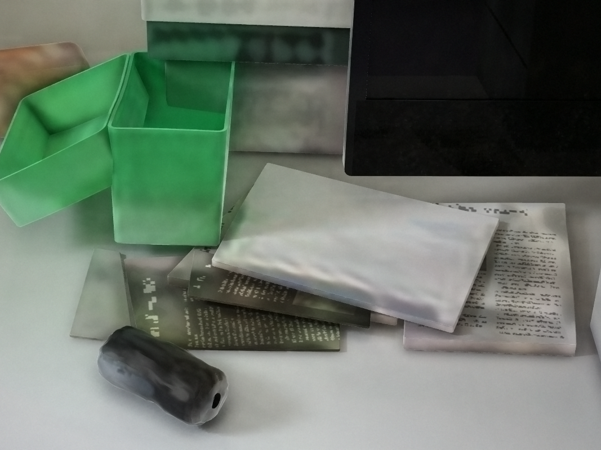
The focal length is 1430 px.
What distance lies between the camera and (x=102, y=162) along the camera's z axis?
86.7 cm

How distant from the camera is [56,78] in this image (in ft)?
3.274

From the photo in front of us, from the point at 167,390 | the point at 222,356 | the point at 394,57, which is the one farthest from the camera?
the point at 394,57

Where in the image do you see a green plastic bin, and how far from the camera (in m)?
[150,171], 0.870 m

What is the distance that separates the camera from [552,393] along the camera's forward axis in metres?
0.809

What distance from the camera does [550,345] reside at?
0.832 meters

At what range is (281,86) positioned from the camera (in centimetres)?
98.6

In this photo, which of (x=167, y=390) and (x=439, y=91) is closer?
(x=167, y=390)

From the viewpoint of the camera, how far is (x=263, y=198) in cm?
94.1

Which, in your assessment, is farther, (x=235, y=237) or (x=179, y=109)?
(x=179, y=109)

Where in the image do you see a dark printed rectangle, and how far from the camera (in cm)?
(205, 277), 87.1 cm

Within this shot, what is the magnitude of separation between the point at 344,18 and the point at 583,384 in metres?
0.293

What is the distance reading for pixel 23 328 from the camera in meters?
0.842

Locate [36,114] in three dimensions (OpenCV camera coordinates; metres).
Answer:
(-0.184, -0.077, 0.996)

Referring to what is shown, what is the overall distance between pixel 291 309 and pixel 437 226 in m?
0.129

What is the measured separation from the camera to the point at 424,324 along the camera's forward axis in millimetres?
838

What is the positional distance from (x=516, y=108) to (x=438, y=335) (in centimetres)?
16.5

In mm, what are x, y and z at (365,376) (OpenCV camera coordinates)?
(37, 86, 816)

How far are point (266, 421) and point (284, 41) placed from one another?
290mm
